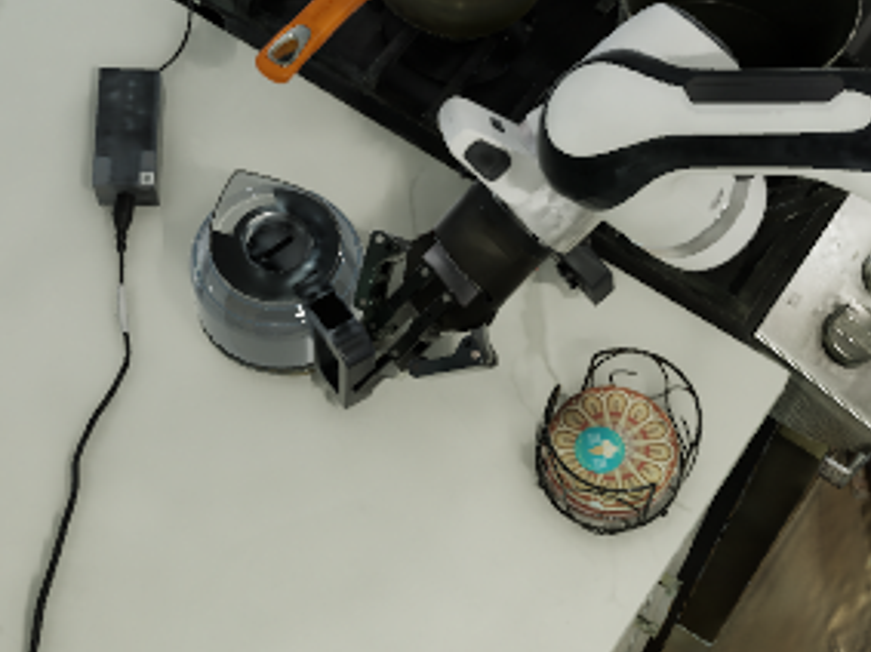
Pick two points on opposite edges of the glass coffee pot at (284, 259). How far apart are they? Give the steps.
Physical size ≈ 13.6 cm
Edge pixels: (259, 371), (329, 203)
Apparent size = √((329 − 259)² + (371 − 203)²) = 182 px
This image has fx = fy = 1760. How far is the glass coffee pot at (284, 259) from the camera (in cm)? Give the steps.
Distance = focal length × physical size ÷ apparent size = 1760 × 13.6 ÷ 182 = 131.5 cm
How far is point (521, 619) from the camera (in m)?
1.31
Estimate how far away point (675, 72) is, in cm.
106.8
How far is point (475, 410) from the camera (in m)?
1.37
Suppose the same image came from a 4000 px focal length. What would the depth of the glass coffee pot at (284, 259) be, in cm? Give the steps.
Distance = focal length × physical size ÷ apparent size = 4000 × 13.6 ÷ 182 = 298.9 cm
